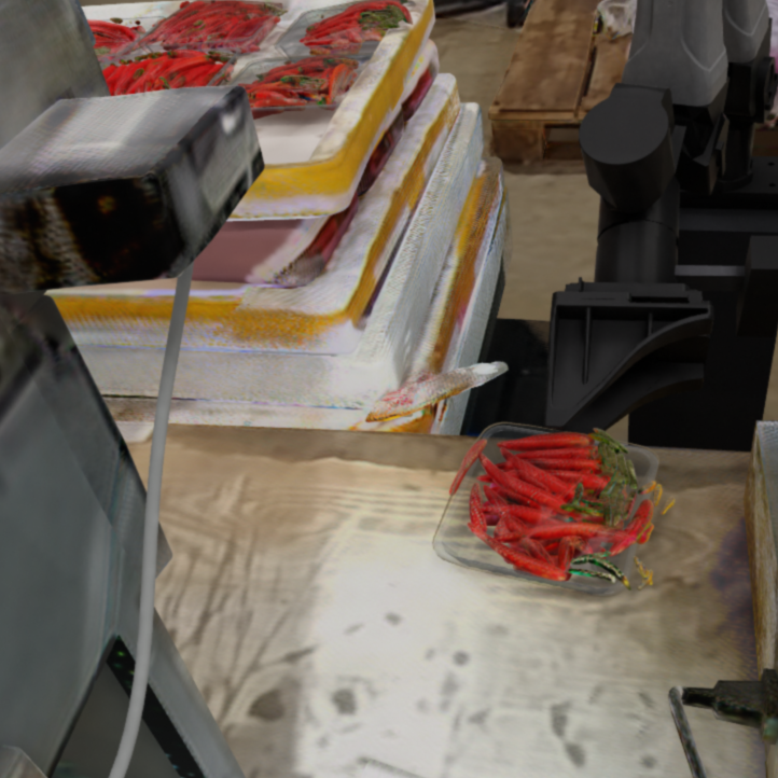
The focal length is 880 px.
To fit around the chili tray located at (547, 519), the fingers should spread 5 inches.
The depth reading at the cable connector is 16 inches.
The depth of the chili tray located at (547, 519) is 21 inches.
